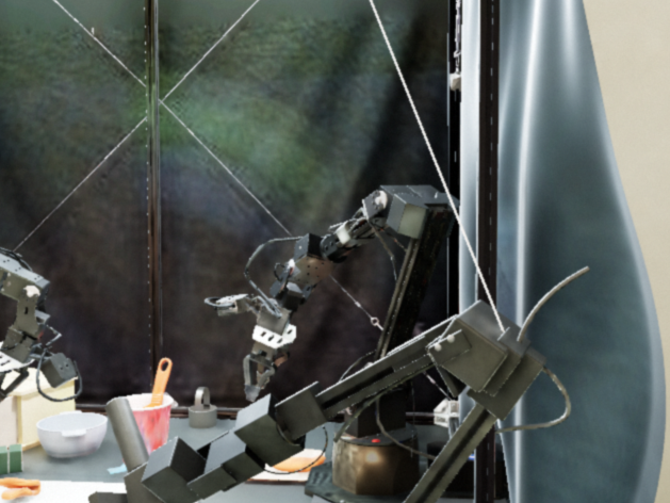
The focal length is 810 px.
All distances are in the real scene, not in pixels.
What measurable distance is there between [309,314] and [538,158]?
3.045 feet

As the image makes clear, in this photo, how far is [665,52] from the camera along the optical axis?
2255 mm

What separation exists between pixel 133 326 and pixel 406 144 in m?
0.67

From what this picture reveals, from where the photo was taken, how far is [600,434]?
735 millimetres

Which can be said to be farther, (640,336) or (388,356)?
(640,336)

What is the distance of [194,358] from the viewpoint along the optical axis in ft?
5.48

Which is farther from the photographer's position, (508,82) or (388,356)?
(508,82)

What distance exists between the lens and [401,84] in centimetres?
158.8

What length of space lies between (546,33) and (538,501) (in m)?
0.45

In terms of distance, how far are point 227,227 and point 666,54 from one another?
138.8cm

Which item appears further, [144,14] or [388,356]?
[144,14]

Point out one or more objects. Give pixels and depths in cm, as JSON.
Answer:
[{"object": "round ring", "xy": [203, 418], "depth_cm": 158.5}, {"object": "light blue bowl", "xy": [68, 438], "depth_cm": 139.4}]

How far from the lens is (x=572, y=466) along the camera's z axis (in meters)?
0.76

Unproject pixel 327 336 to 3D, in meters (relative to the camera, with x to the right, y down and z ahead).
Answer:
(-0.015, 0.171, 1.642)

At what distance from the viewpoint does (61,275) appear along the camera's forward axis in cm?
168.2

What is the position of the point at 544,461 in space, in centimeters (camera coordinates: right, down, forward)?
(20.4, 20.4, 78.6)

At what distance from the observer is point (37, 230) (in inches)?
66.11

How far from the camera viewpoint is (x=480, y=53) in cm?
82.4
